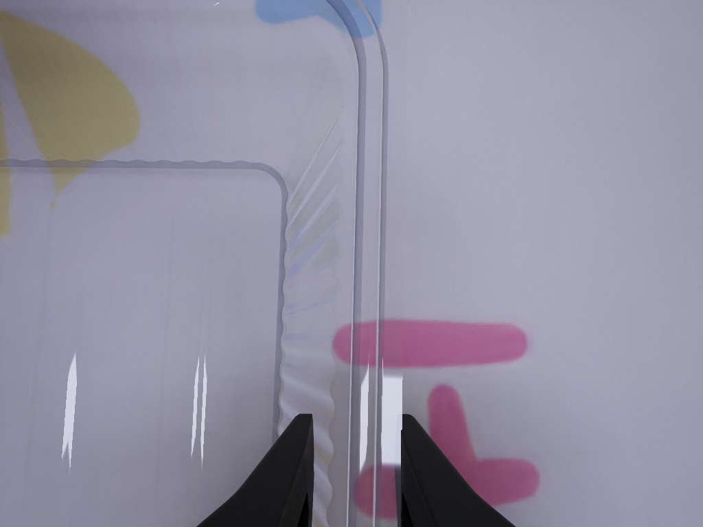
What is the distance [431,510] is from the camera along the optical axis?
0.233 ft

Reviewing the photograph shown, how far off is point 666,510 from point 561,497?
0.03 metres

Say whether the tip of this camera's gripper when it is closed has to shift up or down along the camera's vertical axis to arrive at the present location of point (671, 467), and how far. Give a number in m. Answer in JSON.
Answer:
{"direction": "down", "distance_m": 0.024}

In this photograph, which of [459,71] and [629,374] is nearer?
[629,374]

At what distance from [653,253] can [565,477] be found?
7.5 centimetres

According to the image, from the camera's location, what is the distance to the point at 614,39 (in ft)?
0.62

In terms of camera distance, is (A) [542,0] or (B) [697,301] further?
(A) [542,0]

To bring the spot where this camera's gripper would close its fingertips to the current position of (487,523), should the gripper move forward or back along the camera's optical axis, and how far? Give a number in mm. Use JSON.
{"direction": "back", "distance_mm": 44}

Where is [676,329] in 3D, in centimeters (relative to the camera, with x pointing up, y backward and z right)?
(-2.0, -16.9, 9.9)

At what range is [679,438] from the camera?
16.3 centimetres

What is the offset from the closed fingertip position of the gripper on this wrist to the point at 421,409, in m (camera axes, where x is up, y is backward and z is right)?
(-0.008, -0.051, 0.020)

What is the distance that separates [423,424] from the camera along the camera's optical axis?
16.2 cm

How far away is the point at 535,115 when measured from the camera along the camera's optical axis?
0.18m

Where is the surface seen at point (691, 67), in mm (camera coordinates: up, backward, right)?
(67, -188, 116)

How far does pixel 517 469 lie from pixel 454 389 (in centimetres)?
2.9

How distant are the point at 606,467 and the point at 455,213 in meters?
0.09

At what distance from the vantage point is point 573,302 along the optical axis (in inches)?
6.71

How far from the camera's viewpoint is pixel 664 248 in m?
0.17

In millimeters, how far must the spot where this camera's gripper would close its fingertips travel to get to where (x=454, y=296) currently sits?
71

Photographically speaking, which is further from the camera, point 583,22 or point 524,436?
point 583,22

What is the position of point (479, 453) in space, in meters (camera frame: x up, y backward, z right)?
(-0.055, -0.161, 0.037)

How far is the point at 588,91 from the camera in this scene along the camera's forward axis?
0.19m

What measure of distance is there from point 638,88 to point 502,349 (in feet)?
0.33

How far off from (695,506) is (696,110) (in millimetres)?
125

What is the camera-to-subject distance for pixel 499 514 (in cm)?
7.0
